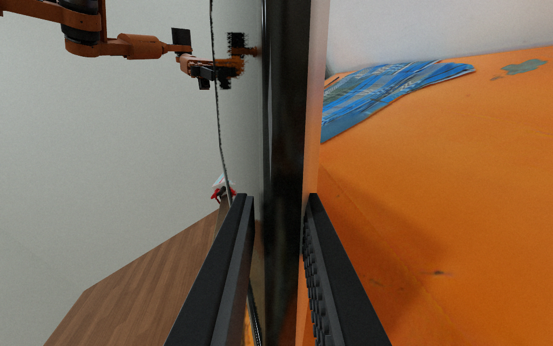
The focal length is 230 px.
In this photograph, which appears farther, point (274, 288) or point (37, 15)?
point (37, 15)

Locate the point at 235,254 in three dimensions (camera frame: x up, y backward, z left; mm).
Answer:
(-24, -68, 12)

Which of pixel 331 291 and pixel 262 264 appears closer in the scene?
pixel 331 291

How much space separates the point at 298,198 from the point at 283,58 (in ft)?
0.14

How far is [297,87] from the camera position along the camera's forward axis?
68 mm

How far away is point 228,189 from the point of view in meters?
0.36

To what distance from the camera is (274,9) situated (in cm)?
6.0

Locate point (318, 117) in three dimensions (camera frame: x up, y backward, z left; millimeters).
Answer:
(25, -108, -20)

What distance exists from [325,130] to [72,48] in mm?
581

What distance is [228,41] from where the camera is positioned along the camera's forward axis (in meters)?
0.18

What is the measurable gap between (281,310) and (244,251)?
41 millimetres

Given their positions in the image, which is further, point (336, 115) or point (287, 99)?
point (336, 115)

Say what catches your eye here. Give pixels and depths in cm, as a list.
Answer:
- blue checked cloth [348, 106]: 66.8 cm

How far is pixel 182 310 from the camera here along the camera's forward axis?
0.169 feet

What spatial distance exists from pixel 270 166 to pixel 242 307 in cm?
4.3

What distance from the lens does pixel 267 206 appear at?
0.08m

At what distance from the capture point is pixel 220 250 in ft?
0.23

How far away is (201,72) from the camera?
566mm
